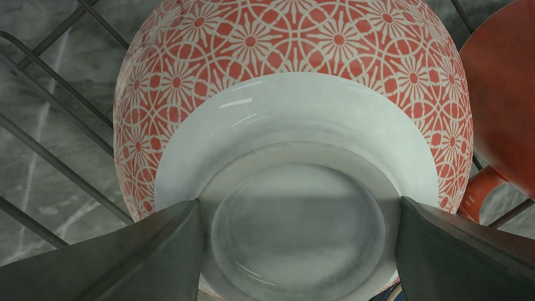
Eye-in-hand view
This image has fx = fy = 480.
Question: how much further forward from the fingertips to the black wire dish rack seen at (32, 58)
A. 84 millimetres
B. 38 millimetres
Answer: A.

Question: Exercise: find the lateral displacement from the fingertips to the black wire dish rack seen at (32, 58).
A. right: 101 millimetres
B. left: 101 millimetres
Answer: B.

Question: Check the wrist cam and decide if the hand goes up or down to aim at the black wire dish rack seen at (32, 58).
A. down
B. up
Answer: B.

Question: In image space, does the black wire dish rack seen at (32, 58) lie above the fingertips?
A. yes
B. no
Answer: A.

